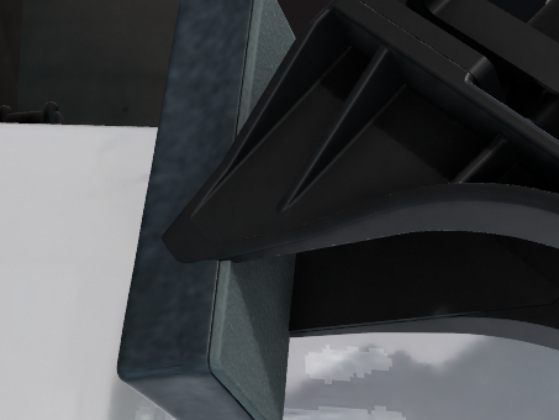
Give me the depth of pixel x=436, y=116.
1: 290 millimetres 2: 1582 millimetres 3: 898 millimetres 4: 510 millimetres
1: 290 millimetres

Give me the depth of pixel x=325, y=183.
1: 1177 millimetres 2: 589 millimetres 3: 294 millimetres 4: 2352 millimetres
3: 294 millimetres

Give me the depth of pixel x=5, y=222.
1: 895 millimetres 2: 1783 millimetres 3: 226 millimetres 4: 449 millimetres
4: 449 millimetres

